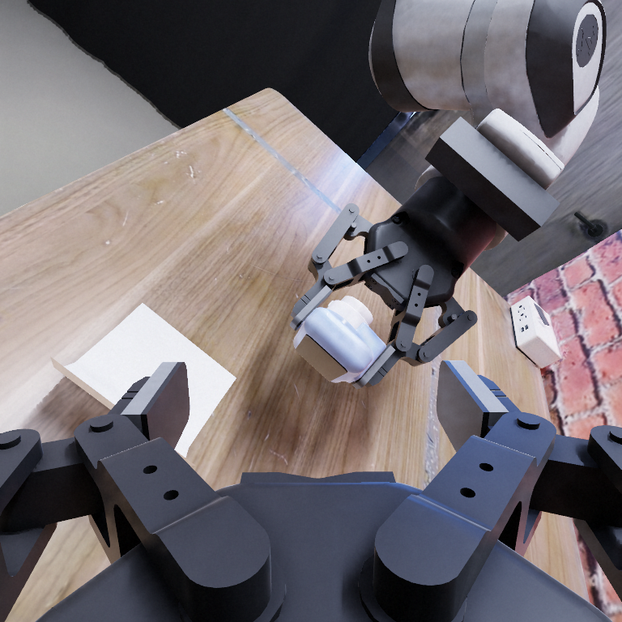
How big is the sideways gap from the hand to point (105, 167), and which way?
Left: 20.5 cm
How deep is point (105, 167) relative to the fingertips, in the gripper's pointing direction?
32.6 cm
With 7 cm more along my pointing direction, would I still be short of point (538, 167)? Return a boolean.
True
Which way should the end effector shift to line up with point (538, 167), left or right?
Right
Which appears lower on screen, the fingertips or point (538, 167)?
The fingertips
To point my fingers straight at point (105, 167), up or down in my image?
Up
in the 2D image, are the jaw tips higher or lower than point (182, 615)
Higher
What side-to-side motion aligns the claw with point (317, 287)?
Right: 0.5 cm
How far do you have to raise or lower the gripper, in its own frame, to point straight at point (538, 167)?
Up: 7.6 cm
